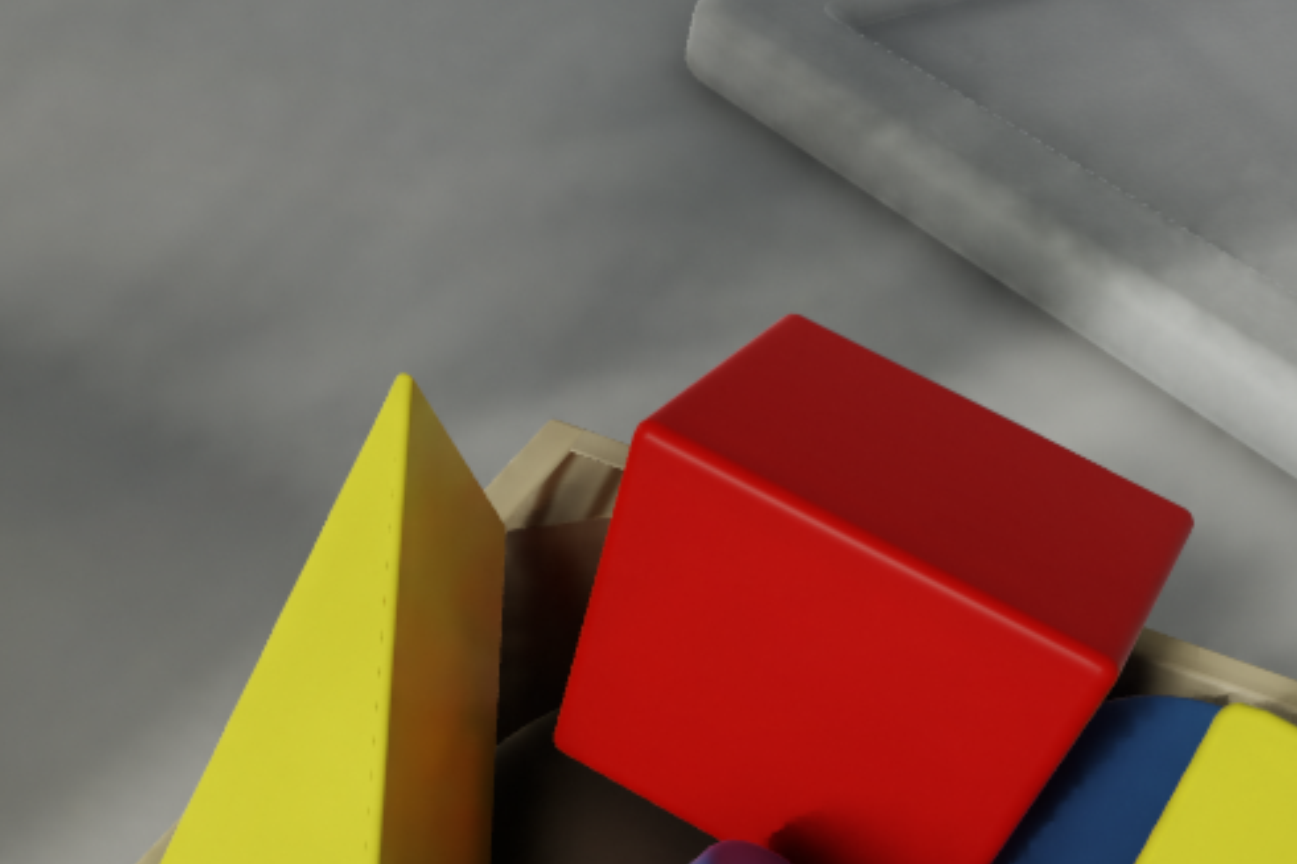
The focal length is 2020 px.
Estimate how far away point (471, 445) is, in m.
0.294
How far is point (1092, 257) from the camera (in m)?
0.327
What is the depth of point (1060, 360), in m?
0.327
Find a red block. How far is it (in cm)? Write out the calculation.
Location: (862, 590)
Opposite edges: (615, 506), (1074, 741)
Apparent size = sqrt((1074 - 615)^2 + (741 - 506)^2) = 516 px
True size: about 3.8 cm
Depth = focal length * true size / apparent size = 2020 * 3.8 / 516 = 14.9 cm
